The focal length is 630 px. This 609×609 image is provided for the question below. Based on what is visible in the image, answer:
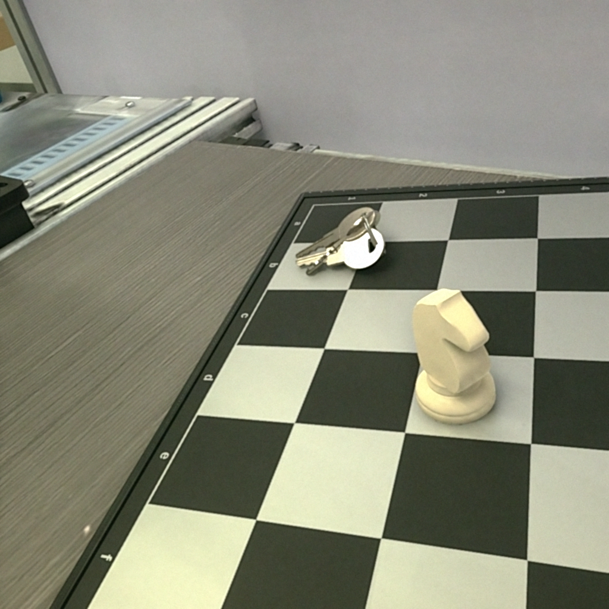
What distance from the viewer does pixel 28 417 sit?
0.264 meters

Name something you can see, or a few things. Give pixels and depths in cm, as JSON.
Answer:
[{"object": "silver keys", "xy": [360, 231], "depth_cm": 26.0}]

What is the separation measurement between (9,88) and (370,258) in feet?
2.376

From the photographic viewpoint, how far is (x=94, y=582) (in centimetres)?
16.9

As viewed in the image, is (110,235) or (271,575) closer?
(271,575)

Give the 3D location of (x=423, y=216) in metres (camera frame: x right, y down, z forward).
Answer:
(0.054, -0.040, 0.286)

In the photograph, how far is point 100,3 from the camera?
0.594 m

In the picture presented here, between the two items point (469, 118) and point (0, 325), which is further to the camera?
point (469, 118)

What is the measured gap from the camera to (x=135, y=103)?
60.0 cm

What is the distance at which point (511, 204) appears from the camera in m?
0.278

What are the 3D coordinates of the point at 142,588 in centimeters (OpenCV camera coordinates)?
(-4.2, 7.4, 16.5)

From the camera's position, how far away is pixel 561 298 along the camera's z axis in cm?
22.1

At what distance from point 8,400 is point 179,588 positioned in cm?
15.3

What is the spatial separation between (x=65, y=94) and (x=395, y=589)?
2.204ft

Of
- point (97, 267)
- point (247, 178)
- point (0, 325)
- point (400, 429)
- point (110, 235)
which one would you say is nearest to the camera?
point (400, 429)

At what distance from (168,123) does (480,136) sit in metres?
0.263

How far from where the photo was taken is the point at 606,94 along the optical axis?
0.381m

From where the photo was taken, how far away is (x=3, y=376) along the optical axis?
0.291 m
